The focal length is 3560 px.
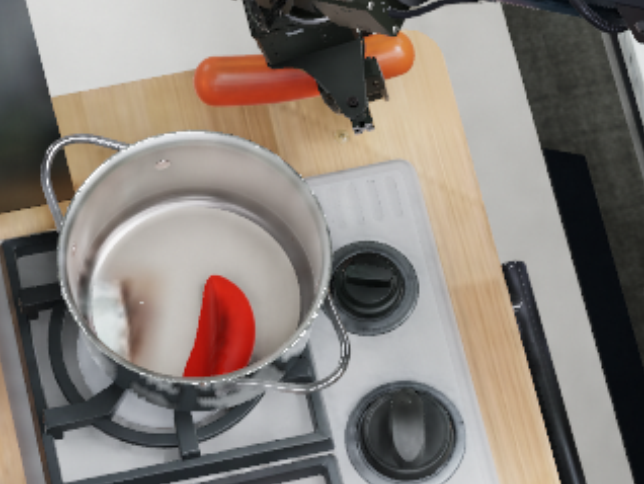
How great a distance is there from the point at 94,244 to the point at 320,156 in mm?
136

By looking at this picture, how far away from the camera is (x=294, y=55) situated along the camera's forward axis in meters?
1.706

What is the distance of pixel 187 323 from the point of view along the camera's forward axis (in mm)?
1712

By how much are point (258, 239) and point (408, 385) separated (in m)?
0.102

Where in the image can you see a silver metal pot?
(124, 244)

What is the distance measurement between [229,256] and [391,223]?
8.8cm

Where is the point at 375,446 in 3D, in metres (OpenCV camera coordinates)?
(0.026, 0.098, 1.703)

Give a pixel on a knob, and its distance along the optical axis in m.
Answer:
[406, 452], 1.690 m

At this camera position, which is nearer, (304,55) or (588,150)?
(304,55)

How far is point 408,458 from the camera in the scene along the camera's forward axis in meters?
1.690

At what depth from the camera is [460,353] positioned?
173.7 cm

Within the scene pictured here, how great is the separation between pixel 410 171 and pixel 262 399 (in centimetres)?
14.3

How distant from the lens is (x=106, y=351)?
5.388ft

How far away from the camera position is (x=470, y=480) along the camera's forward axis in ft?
5.606

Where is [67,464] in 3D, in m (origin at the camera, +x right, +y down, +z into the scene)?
(-0.122, 0.107, 1.707)

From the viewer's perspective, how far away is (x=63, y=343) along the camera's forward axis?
5.682 ft

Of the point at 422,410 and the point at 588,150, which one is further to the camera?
the point at 588,150

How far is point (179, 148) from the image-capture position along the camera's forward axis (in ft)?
5.552
